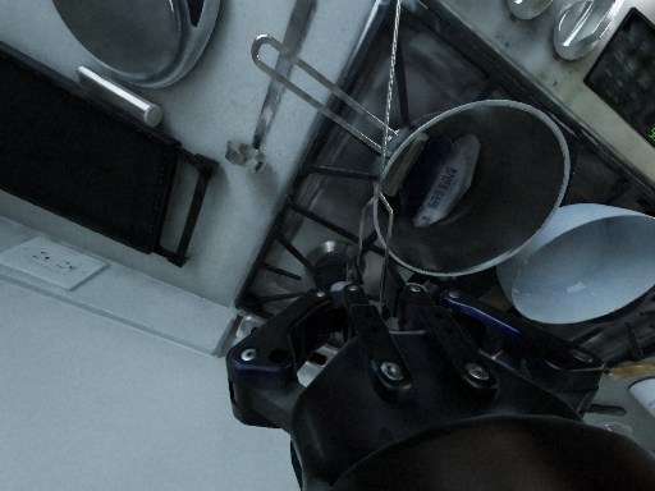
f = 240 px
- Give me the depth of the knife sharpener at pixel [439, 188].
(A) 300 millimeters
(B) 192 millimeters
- (A)
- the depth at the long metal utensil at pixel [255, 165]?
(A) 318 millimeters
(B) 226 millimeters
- (A)
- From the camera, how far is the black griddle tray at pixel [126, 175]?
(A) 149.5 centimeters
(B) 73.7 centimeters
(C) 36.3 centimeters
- (C)
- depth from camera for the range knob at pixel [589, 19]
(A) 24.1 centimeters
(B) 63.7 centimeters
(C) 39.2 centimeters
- (A)
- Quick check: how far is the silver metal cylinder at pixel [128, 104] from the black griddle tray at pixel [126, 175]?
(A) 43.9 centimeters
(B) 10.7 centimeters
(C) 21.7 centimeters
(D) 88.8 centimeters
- (B)
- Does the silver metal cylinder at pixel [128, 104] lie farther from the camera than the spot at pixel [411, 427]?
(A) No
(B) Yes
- (B)
